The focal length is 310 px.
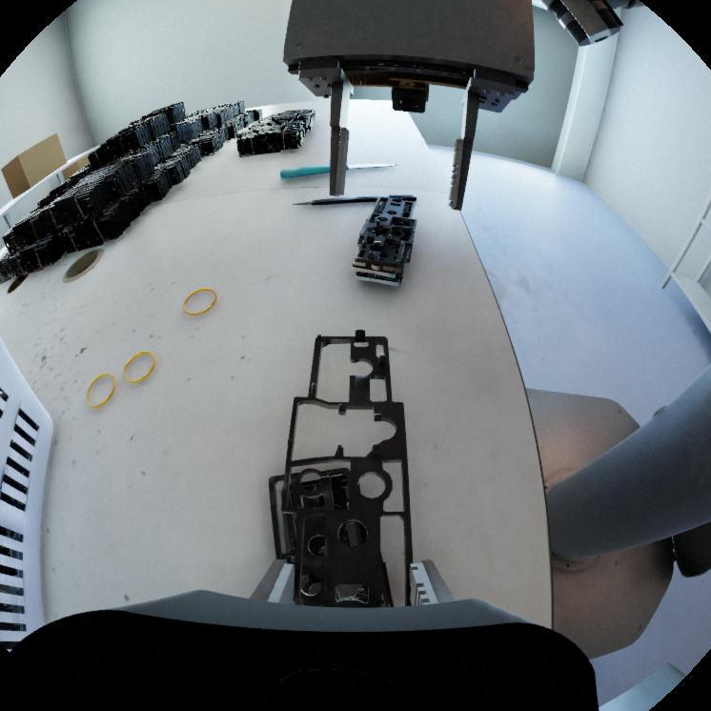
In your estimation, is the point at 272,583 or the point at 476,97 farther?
the point at 476,97

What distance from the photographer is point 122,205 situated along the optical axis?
0.321 metres

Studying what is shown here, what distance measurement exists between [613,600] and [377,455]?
652mm

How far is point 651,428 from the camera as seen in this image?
9.45 inches

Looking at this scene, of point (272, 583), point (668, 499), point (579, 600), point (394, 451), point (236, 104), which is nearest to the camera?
point (272, 583)

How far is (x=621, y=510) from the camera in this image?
0.810 ft

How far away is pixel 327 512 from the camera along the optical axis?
0.097m

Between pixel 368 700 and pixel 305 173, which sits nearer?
pixel 368 700

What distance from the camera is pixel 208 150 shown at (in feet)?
1.770

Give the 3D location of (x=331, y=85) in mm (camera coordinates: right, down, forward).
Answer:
(-15, -165, 142)

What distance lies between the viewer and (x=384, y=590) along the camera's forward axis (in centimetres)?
10.5

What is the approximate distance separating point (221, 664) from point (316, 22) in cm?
24.1

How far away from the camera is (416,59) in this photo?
118 mm

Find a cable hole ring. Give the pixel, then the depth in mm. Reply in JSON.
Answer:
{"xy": [90, 263], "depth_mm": 332}

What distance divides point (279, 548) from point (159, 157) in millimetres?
608

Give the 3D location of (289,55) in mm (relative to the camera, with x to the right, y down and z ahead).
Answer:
(-40, -177, 123)

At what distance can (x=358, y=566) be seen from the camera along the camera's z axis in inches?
3.35

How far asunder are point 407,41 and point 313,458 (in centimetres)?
21.5
